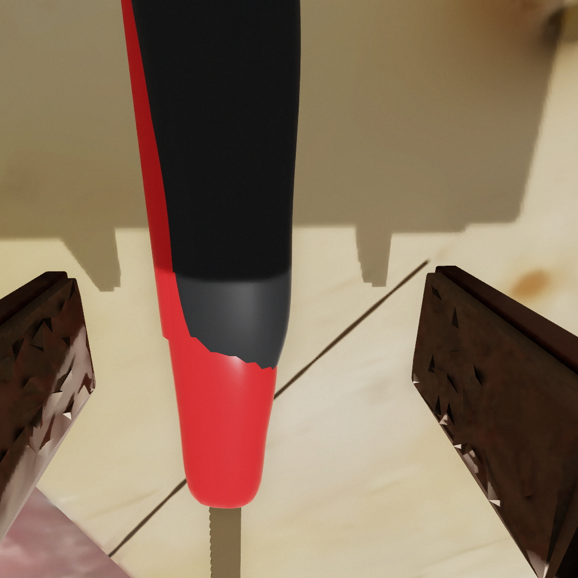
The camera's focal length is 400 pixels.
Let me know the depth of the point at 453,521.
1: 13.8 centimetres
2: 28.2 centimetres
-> 1
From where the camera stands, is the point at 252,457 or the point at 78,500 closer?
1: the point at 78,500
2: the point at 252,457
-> 2
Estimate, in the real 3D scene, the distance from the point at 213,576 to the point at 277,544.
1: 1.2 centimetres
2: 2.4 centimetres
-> 2
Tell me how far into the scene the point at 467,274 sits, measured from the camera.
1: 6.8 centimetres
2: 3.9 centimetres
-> 1
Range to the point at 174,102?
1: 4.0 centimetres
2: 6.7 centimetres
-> 2
